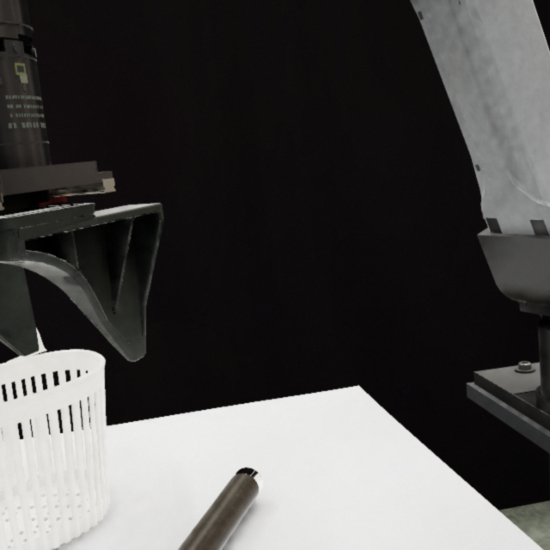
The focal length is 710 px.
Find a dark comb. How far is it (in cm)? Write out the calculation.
Position in the image: (234, 494)
Edge pixels: (210, 505), (237, 525)
Size in pixels = √((237 − 210)² + (525 − 505)²) = 34 px
Actual size ≈ 1.8 cm
Depth = focal length × actual size ÷ size in pixels = 710 × 1.8 ÷ 34 = 37.6 cm
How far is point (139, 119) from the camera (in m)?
1.30
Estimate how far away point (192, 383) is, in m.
1.36
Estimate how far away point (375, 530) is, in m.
0.38
